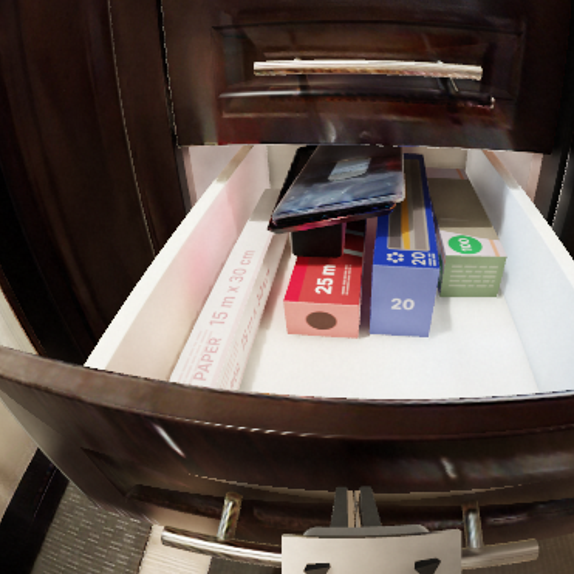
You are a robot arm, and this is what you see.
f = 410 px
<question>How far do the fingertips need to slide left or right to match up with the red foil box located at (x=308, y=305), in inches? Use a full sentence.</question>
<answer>The side offset from the fingertips to the red foil box located at (x=308, y=305) works out to 1.3 inches to the left.</answer>
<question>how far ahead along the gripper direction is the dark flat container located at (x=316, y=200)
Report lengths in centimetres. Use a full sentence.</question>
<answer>Counting only the direction the gripper points, the dark flat container located at (x=316, y=200) is ahead of the jaw tips by 23.7 centimetres.</answer>
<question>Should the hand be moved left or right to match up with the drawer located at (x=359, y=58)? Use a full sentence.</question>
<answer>Compared with the jaws, the drawer located at (x=359, y=58) is off to the right.</answer>
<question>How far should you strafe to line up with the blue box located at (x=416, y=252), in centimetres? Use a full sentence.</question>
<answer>The off-center distance of the blue box located at (x=416, y=252) from the gripper centerline is 6.0 centimetres to the right.</answer>
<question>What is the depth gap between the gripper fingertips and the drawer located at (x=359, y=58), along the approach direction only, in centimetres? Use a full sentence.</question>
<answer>Along the gripper's pointing direction, the drawer located at (x=359, y=58) lies ahead of the fingertips by 19.4 centimetres.</answer>
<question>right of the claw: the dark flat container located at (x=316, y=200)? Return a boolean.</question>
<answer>False</answer>
